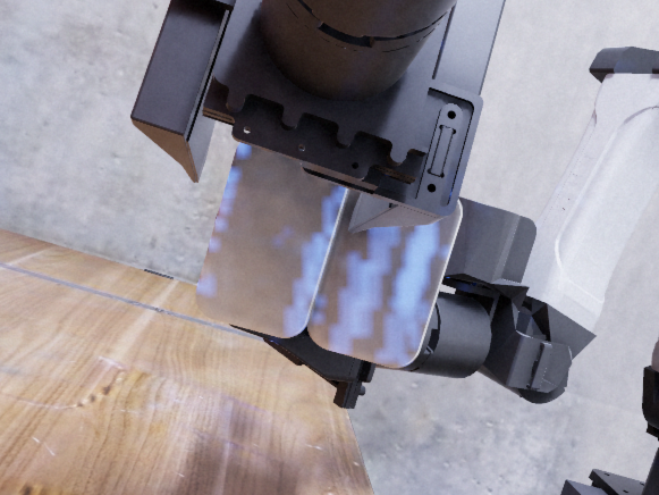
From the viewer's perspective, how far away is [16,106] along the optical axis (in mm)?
1075

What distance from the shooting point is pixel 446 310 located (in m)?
0.491

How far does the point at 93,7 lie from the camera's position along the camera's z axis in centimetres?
107.2

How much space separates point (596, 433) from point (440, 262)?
3.128 ft

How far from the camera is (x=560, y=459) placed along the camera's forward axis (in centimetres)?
120.5

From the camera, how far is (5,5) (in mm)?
1060

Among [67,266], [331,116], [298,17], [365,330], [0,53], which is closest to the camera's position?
[298,17]

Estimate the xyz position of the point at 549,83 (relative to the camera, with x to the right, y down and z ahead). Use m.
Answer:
(0.330, -0.246, 1.144)

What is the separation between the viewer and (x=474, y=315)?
506 millimetres

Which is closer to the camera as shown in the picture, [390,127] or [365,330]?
[390,127]

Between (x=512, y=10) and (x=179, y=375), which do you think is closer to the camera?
(x=179, y=375)

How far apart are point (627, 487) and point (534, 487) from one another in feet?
1.604

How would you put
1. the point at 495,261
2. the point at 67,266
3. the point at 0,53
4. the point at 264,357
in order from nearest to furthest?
the point at 495,261
the point at 264,357
the point at 67,266
the point at 0,53

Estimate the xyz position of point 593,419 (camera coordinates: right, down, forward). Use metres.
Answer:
(0.418, 0.272, 1.204)

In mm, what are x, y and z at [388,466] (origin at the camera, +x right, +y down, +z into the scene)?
(91, 339, 1180)

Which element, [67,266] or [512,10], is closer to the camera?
[67,266]

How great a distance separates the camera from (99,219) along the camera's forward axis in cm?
110.1

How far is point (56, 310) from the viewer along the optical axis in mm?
759

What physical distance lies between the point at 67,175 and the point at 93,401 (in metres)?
0.613

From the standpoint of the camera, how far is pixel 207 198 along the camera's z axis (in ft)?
3.650

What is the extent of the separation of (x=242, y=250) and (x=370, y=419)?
0.854m

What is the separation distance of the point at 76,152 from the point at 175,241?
0.187 m

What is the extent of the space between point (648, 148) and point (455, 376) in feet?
0.688
